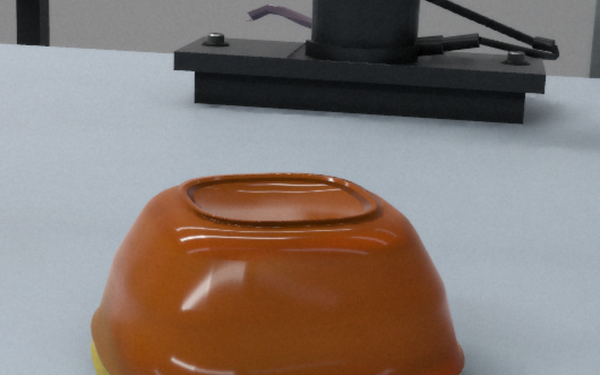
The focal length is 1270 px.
point 399,86 further than 1000 millimetres from cam
Yes or no?
No.

the small orange dish at 181,327 further than 400 millimetres from cam
Yes or no?
No.

point 335,54 further than 420 millimetres from cam
Yes or no?
Yes.

point 94,241 further than 200 millimetres from cam
Yes or no?
Yes.

point 220,367 further than 600 millimetres from cam
Yes or no?
No.

point 51,152 further than 270 millimetres from cam
Yes or no?
Yes.

Range to point 394,96 (millimetres)? Just the number.
711

Checking: how far is the small orange dish at 181,327 from point 335,54 (millimetres)? Just the number.
426

